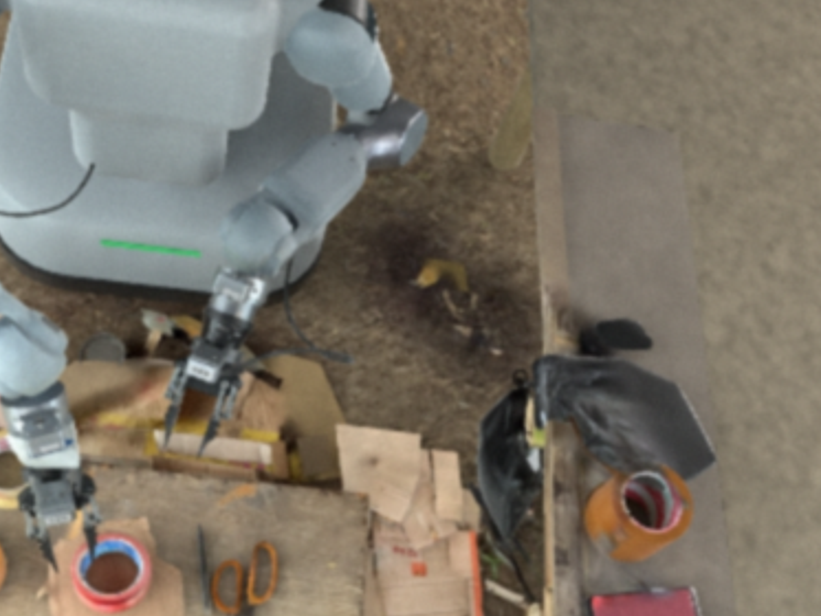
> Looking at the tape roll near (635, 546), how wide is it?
Best guess: 0.13 metres.
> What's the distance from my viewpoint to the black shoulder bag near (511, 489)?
Maybe 1.49 metres.
